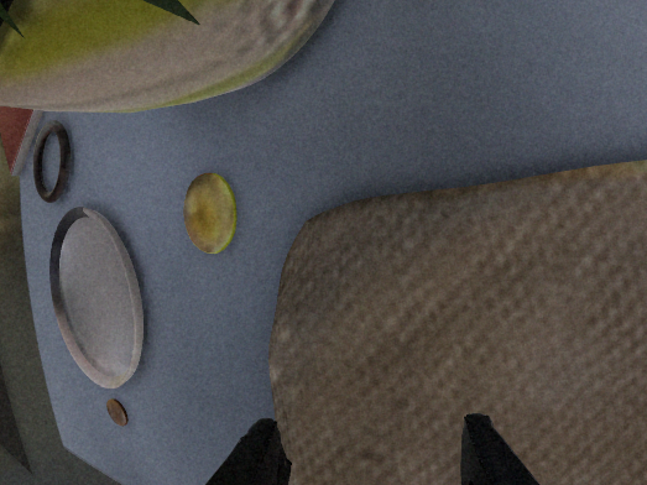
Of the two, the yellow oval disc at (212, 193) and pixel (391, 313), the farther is the yellow oval disc at (212, 193).
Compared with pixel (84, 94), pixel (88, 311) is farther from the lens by 202 mm.
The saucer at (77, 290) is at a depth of 347 mm.
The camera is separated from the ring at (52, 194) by 352 mm.
